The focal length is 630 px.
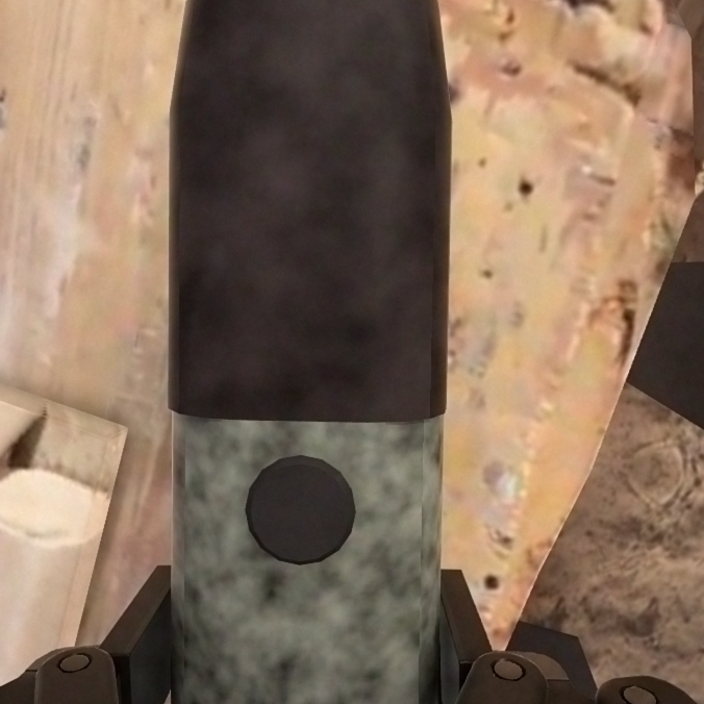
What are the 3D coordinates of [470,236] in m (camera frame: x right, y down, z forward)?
(0.038, -0.037, 0.204)

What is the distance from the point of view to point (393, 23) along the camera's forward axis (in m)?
0.110

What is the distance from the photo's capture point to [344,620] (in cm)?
11.7

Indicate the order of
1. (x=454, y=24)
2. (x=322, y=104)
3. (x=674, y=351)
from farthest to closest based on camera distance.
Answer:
(x=674, y=351)
(x=454, y=24)
(x=322, y=104)

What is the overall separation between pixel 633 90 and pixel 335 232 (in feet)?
0.437

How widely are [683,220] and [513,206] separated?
0.164ft

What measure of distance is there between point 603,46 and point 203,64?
0.137 metres

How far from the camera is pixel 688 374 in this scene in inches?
21.35

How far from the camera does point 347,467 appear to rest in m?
0.114

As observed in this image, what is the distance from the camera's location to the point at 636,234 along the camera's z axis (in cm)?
19.7

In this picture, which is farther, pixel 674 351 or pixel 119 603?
pixel 674 351

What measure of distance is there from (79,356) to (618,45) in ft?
0.678

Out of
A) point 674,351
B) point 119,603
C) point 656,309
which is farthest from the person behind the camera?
point 656,309

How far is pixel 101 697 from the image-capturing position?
9.7cm

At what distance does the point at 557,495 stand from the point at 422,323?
12.1 cm

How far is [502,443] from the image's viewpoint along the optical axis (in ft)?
0.693

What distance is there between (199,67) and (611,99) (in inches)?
5.39

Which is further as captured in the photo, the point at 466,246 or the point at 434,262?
the point at 466,246

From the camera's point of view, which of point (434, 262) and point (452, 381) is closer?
point (434, 262)

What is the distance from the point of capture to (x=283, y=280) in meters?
0.111

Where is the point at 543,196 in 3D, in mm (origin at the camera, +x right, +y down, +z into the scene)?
(60, -49, 199)

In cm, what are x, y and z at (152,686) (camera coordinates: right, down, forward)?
(-3.9, 6.6, 12.7)

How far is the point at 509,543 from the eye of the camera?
8.48 inches
